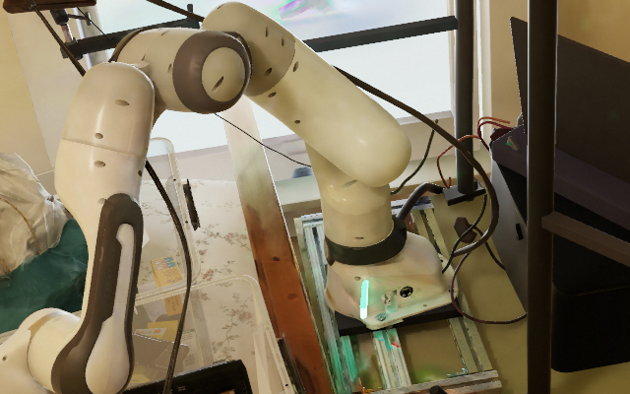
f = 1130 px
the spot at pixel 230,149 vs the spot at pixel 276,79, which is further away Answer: The spot at pixel 230,149
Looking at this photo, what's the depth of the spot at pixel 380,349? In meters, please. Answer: 1.81 m
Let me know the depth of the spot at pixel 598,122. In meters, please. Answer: 1.74 m
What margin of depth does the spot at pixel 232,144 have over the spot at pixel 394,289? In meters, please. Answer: 0.39 m
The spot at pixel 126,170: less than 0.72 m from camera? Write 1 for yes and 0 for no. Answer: 0
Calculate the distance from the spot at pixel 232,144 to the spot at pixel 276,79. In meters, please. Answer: 0.69 m
